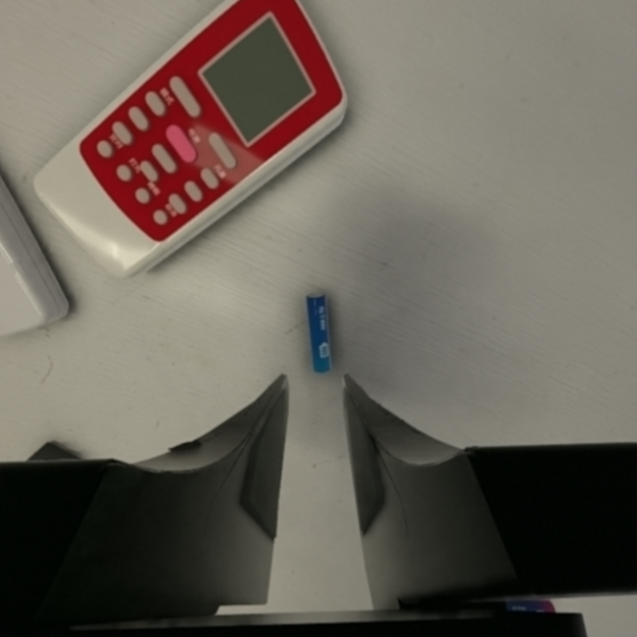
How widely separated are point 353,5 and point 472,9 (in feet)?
0.15

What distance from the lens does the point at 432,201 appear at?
0.465 ft

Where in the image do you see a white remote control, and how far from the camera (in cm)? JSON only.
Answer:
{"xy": [174, 118], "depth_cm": 11.2}

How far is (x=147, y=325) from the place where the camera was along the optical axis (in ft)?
0.53

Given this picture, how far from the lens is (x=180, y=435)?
188mm

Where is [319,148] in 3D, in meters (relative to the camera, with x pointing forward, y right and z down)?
(0.133, 0.000, -0.077)

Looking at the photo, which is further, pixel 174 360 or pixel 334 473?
pixel 334 473

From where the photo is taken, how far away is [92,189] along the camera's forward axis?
0.12 meters

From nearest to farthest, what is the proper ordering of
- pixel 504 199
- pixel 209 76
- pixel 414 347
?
pixel 209 76 → pixel 504 199 → pixel 414 347

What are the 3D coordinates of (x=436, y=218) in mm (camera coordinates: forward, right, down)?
(144, 58, -49)

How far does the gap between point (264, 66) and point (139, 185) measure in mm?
66

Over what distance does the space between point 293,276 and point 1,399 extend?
7.47 inches

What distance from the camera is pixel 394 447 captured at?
0.207 feet

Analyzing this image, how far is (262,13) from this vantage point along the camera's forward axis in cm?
10.2

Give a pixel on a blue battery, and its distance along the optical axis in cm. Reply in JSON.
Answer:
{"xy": [313, 317], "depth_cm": 15.1}

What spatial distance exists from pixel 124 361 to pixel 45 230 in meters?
0.07

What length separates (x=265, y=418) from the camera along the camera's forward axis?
93 mm

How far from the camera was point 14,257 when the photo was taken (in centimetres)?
13.3

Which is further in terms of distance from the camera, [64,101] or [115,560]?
[64,101]
